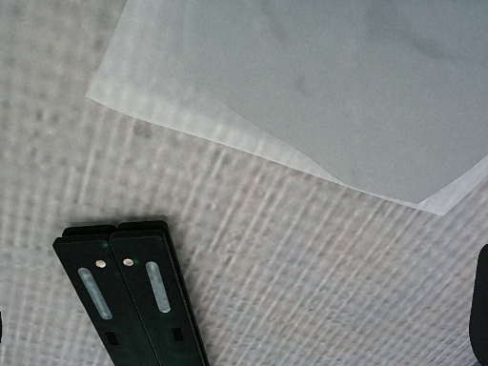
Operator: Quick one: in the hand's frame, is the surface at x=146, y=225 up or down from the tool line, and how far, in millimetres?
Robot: 43 millimetres down
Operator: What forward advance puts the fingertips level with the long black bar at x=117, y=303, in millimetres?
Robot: About 165 millimetres
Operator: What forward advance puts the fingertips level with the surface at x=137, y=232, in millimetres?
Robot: About 148 millimetres
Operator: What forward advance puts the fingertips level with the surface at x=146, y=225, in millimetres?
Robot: About 156 millimetres
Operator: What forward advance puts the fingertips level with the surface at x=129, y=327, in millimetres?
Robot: About 174 millimetres
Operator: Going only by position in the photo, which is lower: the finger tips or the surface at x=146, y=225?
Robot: The finger tips
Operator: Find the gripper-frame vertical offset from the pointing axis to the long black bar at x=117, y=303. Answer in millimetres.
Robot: 96 millimetres down
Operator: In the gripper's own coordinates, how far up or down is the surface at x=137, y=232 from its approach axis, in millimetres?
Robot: 45 millimetres down
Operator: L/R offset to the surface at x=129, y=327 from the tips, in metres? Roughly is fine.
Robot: 0.07 metres left
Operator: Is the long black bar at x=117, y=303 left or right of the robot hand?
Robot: Left
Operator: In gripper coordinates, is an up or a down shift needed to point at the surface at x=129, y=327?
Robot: Down
